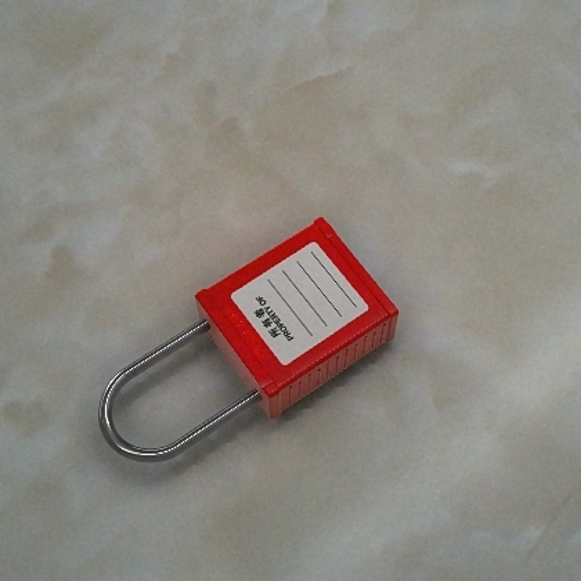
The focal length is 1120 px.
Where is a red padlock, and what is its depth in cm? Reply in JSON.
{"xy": [262, 328], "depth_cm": 31.4}
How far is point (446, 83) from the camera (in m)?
0.38
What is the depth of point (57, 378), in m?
0.33
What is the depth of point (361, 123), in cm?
37.1
